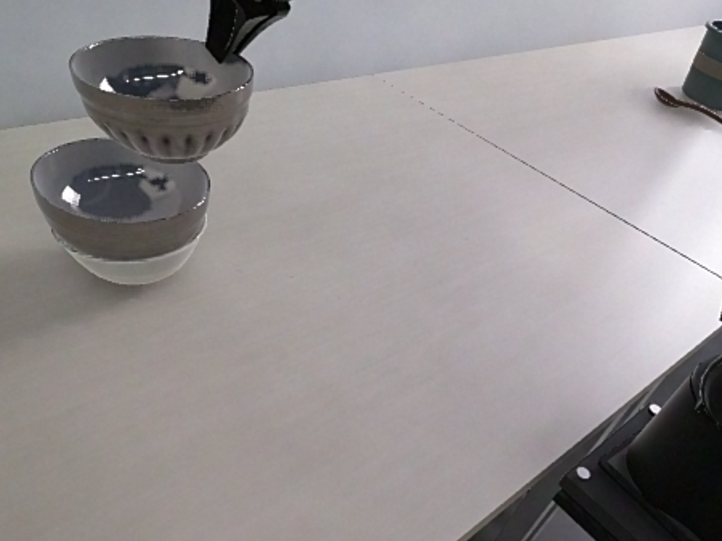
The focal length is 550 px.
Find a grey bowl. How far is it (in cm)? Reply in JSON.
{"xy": [146, 74], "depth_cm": 50.3}
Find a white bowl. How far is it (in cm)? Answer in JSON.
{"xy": [150, 267], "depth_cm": 47.2}
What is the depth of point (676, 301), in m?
0.625
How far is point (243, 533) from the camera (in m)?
0.361
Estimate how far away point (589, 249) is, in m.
0.678
